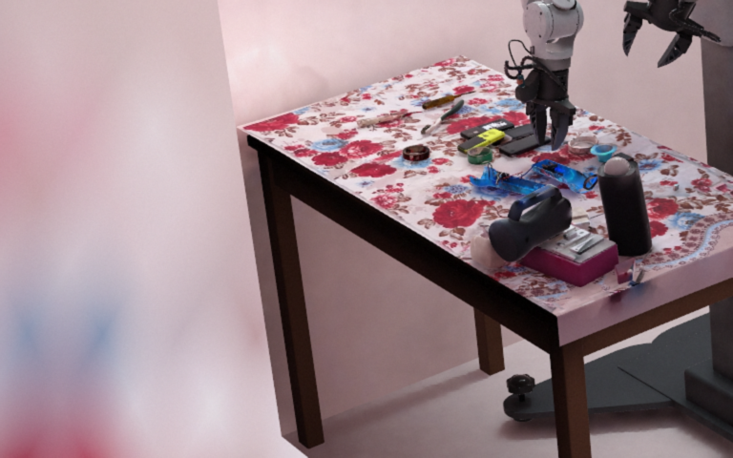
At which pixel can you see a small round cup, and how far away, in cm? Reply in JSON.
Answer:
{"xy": [605, 153], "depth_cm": 450.3}

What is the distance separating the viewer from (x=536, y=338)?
409.6 centimetres

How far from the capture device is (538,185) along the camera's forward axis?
4433mm

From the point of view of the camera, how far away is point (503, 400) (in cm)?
527.1

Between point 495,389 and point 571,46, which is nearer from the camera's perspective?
point 571,46

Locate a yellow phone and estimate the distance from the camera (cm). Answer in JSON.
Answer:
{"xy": [491, 137], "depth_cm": 464.8}

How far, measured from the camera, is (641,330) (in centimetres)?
410.7

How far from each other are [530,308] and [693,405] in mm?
1109

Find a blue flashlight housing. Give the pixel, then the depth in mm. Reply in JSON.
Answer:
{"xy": [487, 176], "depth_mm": 4501}

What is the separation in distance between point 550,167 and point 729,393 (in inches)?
30.19

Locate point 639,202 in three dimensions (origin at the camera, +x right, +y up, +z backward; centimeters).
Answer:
(49.3, 4.7, -408.9)

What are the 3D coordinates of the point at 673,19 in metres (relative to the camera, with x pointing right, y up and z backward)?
(0.535, 0.365, -3.958)

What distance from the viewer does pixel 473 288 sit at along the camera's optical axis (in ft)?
13.931

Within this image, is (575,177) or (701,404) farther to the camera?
(701,404)

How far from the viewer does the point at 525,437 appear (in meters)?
5.109

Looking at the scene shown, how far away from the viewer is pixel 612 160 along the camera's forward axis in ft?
13.363

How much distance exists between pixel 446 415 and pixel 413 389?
0.504 ft

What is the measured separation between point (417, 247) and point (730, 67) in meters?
0.768

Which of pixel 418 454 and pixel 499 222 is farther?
pixel 418 454

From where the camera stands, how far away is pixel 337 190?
4.580 metres
